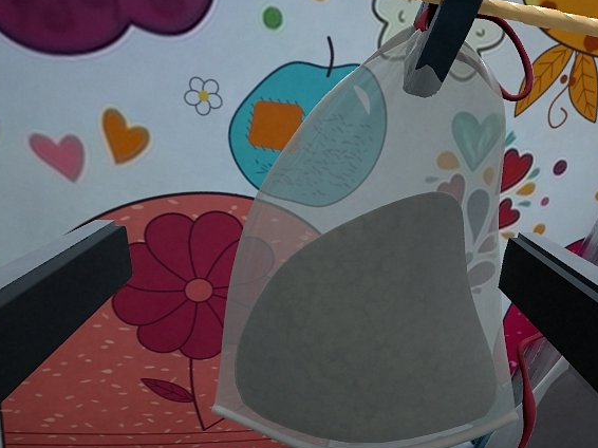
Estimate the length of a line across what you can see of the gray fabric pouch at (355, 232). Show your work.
Physical span: about 8.0 cm
Edge pixels: (243, 228), (498, 239)
Apparent span = sqrt((498 - 243)^2 + (239 - 228)^2) = 255 px
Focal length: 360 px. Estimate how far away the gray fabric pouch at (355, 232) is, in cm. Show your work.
Distance = focal length * physical span / apparent span = 360 * 8.0 / 255 = 11.3 cm
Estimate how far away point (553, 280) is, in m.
0.062
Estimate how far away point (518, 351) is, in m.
0.126
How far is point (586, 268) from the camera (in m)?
0.062
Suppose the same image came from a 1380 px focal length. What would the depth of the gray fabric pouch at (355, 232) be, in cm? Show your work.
Distance = focal length * physical span / apparent span = 1380 * 8.0 / 255 = 43.3 cm
